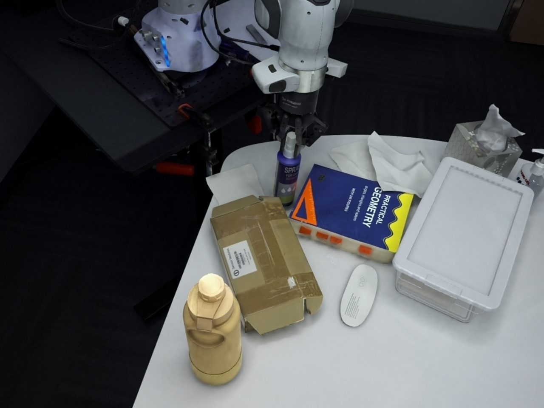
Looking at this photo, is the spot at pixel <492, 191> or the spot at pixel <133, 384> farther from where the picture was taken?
the spot at pixel <133, 384>
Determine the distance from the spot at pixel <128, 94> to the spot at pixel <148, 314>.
31.1 in
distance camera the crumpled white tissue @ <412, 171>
50.8 in
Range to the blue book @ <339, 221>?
45.4 in
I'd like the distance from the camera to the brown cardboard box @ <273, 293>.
40.1 in
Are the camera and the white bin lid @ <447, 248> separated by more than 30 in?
yes
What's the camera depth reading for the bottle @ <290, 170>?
44.0 in
